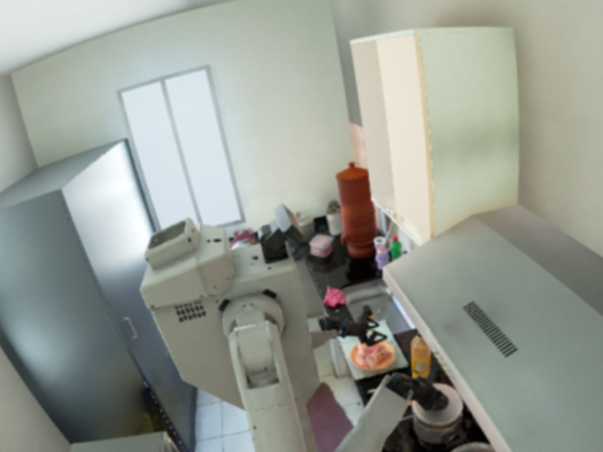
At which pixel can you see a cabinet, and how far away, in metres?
(408, 191), 1.234 metres

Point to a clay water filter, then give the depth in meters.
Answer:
(361,213), 2.426 meters

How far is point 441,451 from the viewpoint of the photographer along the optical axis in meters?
1.17

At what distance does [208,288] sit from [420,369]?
0.98 metres

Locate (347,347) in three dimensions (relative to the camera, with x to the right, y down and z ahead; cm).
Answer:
(21.2, 55.3, 178.9)

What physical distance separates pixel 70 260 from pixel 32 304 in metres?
0.35

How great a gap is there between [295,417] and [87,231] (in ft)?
4.45

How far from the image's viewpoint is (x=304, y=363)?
43.31 inches

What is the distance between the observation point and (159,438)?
1.45m

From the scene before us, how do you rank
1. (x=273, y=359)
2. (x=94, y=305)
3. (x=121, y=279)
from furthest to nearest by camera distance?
(x=121, y=279) > (x=94, y=305) > (x=273, y=359)

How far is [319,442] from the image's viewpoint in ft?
7.40

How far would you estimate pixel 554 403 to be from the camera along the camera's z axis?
55.9cm

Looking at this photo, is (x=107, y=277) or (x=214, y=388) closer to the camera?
(x=214, y=388)

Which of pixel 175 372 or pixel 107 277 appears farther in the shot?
pixel 175 372

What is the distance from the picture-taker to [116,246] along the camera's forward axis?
6.598 ft

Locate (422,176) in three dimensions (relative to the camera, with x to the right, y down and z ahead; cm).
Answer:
(33.8, -14.4, 110.2)

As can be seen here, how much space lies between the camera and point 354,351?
1.73m

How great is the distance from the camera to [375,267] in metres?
2.41

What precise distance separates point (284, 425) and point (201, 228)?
1.852ft
